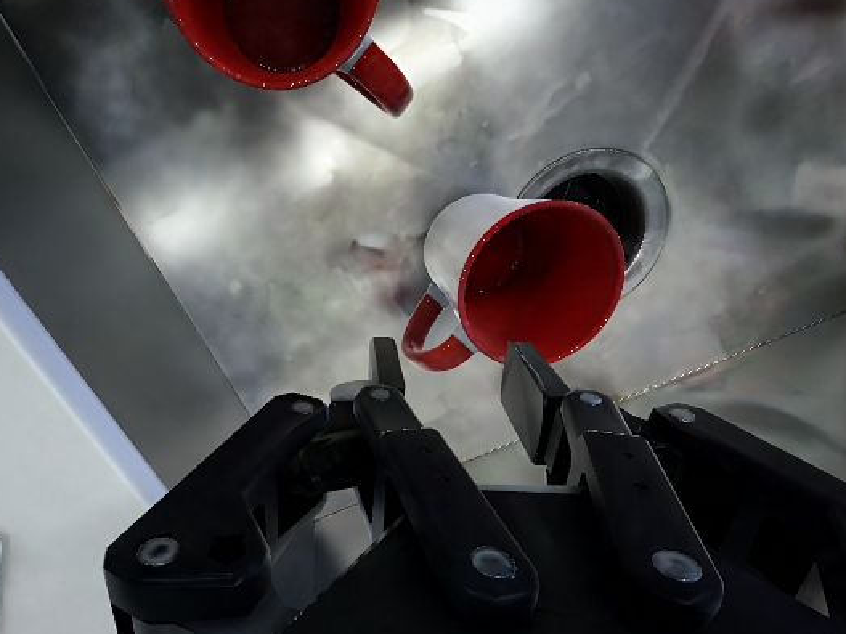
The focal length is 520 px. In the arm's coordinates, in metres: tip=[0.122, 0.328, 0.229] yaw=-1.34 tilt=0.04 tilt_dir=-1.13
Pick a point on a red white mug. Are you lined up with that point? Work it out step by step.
Red white mug: pixel (562, 300)
Where the gripper would land: (381, 237)
Offset right in the picture ~ 0.104 m
Offset up in the picture ~ -0.022 m
Picture right, in the arm's axes = (cos(yaw), sin(yaw)) = (cos(-1.34), sin(-1.34)) = (0.229, -0.973)
Picture up, in the arm's axes = (-sin(yaw), cos(yaw)) = (0.973, 0.229)
Move = offset right * picture right + offset up * picture up = 0.104 * (0.229, -0.973) + (-0.022) * (0.973, 0.229) = (0.002, -0.106) m
Target = tip + move = (0.122, 0.328) + (0.002, -0.106) = (0.124, 0.222) m
Distance to move = sqrt(0.002**2 + (-0.106)**2) = 0.106 m
Lined up (within 0.02 m)? 0.106 >= 0.02, so no
